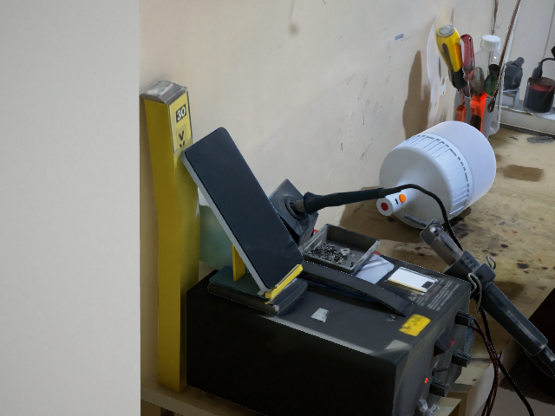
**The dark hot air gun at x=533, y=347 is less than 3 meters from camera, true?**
Yes.

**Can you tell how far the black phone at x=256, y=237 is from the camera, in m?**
The depth is 1.46 meters.

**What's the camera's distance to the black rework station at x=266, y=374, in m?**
It's roughly 1.48 meters from the lens.

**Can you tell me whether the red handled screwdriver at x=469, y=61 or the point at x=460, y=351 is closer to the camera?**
The point at x=460, y=351, I think.

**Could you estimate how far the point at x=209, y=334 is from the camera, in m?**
Somewhere near 1.50 meters.

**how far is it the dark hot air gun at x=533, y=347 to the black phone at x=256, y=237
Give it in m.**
Close to 0.35 meters.

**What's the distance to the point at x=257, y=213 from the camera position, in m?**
Depth: 1.48 meters.

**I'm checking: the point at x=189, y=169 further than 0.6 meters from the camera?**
Yes.

